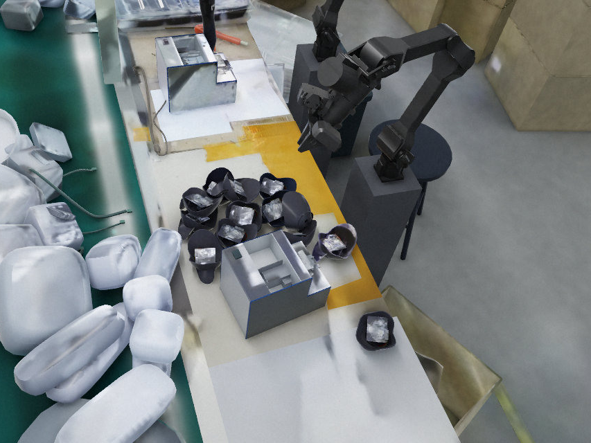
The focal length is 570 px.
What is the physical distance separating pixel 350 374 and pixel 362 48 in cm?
65.1

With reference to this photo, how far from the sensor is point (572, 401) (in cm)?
198.2

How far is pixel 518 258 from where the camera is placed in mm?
2365

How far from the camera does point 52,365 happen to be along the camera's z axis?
928 mm

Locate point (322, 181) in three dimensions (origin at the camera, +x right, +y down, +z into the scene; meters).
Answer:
(0.069, -0.104, 1.447)

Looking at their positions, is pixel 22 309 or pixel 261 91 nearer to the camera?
pixel 22 309

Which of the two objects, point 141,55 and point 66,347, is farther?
point 141,55

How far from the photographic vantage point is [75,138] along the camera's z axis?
1.44 m

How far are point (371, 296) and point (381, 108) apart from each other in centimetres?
181.6

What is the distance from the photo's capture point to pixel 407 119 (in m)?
1.35

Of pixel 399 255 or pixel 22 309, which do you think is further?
pixel 399 255

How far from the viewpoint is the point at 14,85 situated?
1.53 metres

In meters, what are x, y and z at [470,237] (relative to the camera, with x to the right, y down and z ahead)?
(0.746, 0.069, 2.403)

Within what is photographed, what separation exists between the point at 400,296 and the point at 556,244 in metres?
1.06

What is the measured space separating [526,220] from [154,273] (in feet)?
6.27

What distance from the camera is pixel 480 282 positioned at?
2.26 m

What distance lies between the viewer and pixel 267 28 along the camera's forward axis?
7.665ft
